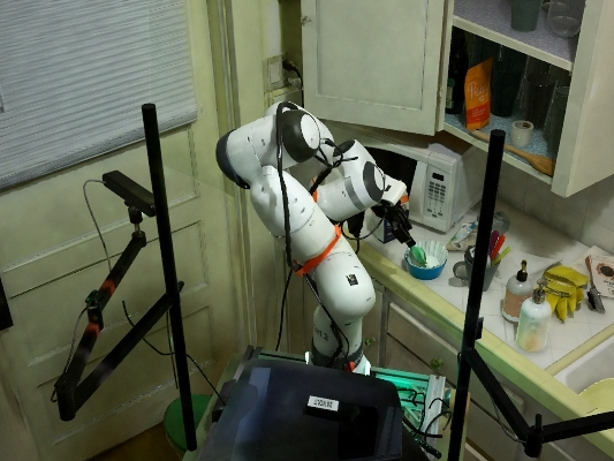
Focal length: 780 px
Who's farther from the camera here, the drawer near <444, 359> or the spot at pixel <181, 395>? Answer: The drawer near <444, 359>.
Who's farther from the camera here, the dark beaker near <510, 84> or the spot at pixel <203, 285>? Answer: The spot at pixel <203, 285>.
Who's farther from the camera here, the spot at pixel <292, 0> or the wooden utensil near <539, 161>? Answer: The spot at pixel <292, 0>.
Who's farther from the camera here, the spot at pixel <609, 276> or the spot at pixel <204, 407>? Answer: The spot at pixel <204, 407>.
